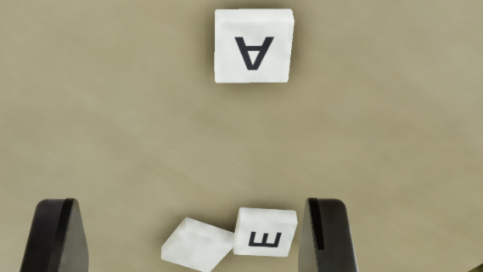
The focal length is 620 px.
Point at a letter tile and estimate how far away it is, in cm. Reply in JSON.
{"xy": [262, 53], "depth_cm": 15.2}
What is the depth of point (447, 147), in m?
0.18
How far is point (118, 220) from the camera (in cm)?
20.6
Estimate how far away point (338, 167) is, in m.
0.19
